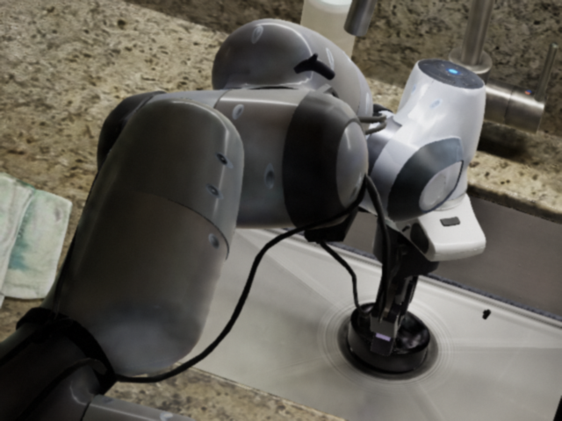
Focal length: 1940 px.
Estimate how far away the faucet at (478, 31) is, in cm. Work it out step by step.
Physical size ≈ 2.4 cm
Edges: (465, 28), (487, 33)
Apparent size = √((487 − 465)² + (33 − 28)²) = 23 px
Depth = focal length × physical size / apparent size = 1940 × 2.4 / 23 = 202.4 cm
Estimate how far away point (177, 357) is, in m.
1.374
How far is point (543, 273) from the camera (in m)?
2.187
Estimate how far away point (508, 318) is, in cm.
221.9
